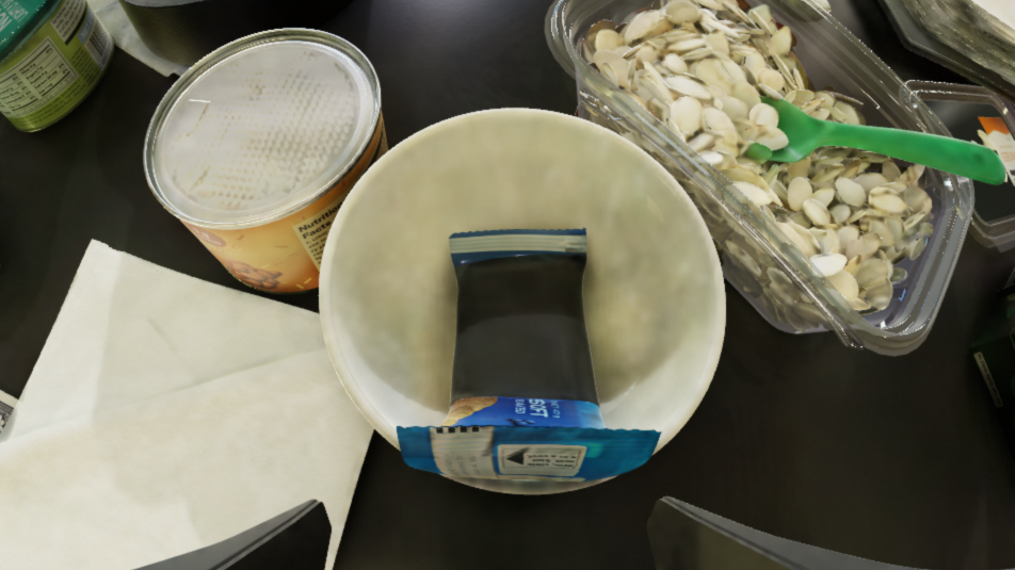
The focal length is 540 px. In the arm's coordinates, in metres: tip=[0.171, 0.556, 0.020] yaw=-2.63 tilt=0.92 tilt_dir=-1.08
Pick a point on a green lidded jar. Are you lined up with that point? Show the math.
Green lidded jar: at (59, 61)
Where the gripper would land if lowered straight down: (477, 503)
Error right in the picture ≈ -0.225 m
Error up in the picture ≈ 0.208 m
Picture right, in the arm's axes = (cos(yaw), sin(yaw)) = (cos(-2.63), sin(-2.63)) = (-0.872, -0.490)
Picture up, in the arm's axes = (-sin(yaw), cos(yaw)) = (0.490, -0.872)
Move = error right · picture right + error up · picture up = -0.225 · (-0.872, -0.490) + 0.208 · (0.490, -0.872) = (0.298, -0.071) m
Goal = tip + move = (0.171, 0.556) + (0.298, -0.071) = (0.469, 0.485) m
Distance to move = √(0.298² + (-0.071)²) = 0.306 m
Lined up (within 0.02 m)? 0.306 ≥ 0.02, so no
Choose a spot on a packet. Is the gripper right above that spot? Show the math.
Packet: at (519, 339)
Where the gripper would land if lowered straight down: (477, 503)
Error right in the picture ≈ 0.011 m
Error up in the picture ≈ 0.051 m
Picture right, in the arm's axes = (cos(yaw), sin(yaw)) = (cos(-2.63), sin(-2.63)) = (-0.872, -0.490)
Picture up, in the arm's axes = (-sin(yaw), cos(yaw)) = (0.490, -0.872)
Move = error right · picture right + error up · picture up = 0.011 · (-0.872, -0.490) + 0.051 · (0.490, -0.872) = (0.015, -0.050) m
Goal = tip + move = (0.171, 0.556) + (0.015, -0.050) = (0.186, 0.506) m
Distance to move = √(0.015² + (-0.050)²) = 0.052 m
Lined up (within 0.02 m)? 0.052 ≥ 0.02, so no
